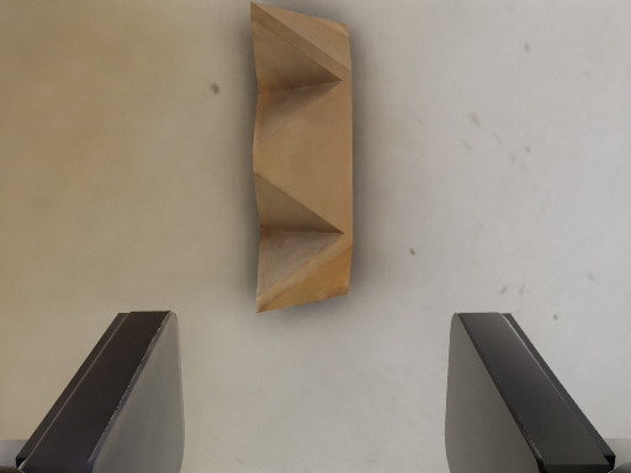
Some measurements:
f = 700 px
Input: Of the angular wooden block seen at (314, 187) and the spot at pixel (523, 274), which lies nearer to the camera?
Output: angular wooden block seen at (314, 187)
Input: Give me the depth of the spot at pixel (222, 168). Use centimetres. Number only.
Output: 16.8
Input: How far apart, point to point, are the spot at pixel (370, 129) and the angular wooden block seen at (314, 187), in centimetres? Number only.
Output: 2.9
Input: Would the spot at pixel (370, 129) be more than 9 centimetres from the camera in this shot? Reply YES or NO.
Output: YES
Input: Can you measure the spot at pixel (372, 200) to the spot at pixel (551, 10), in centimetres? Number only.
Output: 6.1
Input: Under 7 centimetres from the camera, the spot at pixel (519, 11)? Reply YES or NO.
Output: NO
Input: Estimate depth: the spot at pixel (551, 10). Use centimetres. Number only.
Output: 16.5
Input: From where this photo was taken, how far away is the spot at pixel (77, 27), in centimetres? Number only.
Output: 16.5
